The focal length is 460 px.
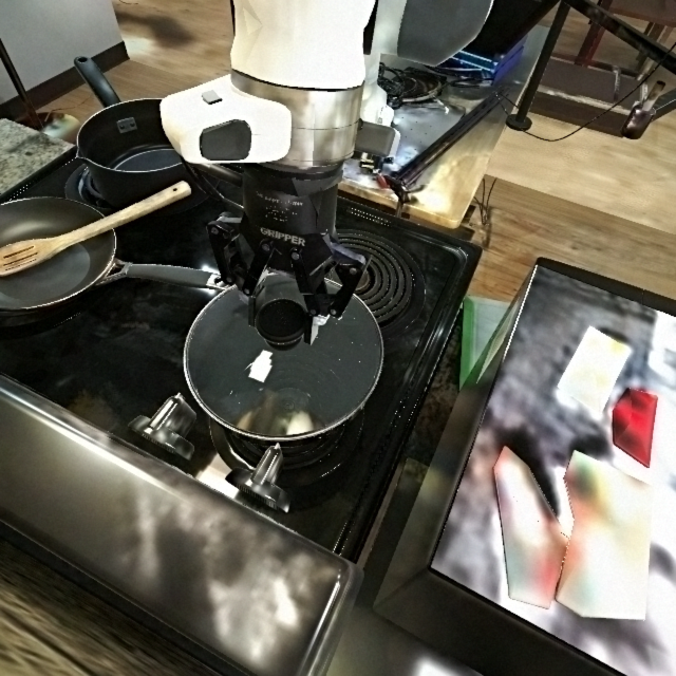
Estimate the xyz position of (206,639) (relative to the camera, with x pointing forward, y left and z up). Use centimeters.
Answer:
(19.3, 5.6, -12.7)

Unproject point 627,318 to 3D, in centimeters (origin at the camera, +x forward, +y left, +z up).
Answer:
(39.0, -24.7, 1.7)

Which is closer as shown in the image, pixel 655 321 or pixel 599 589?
pixel 599 589

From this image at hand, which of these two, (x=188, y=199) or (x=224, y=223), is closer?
(x=224, y=223)

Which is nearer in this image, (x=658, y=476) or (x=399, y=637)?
(x=658, y=476)

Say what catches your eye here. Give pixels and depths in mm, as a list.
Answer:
- stove knob [259, 482]: 270 mm
- white packet [584, 383]: 346 mm
- red packet [633, 428]: 325 mm
- wooden utensil [22, 251]: 656 mm

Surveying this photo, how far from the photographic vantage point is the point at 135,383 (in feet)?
1.912

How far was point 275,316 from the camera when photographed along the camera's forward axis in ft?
1.414

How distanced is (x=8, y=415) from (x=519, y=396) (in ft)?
1.061

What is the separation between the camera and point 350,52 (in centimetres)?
27.2

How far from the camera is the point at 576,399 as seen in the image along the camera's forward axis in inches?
13.39

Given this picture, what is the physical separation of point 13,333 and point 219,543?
55.8 cm

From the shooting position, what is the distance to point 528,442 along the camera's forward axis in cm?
31.8

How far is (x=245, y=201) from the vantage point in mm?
346

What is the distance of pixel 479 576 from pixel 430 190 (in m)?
0.950

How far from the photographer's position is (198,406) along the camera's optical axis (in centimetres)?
57.1

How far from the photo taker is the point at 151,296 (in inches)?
26.24

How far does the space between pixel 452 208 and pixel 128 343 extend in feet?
2.466
